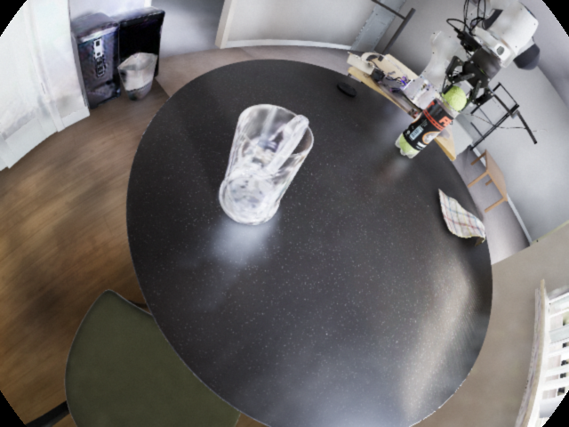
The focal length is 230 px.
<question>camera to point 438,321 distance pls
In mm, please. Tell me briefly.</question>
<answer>370 mm or so.</answer>
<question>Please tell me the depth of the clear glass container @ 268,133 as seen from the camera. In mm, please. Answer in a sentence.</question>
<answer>I'd say 293 mm.</answer>
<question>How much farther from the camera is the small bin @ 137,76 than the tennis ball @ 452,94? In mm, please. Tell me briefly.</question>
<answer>Something like 714 mm.</answer>
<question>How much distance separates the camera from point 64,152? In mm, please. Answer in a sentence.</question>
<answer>It's about 954 mm away.</answer>
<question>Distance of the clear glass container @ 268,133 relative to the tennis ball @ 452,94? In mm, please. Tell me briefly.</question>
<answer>Somewhere around 482 mm.</answer>
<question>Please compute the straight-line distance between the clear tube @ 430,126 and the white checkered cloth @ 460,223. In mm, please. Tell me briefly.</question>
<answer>Roughly 292 mm.</answer>
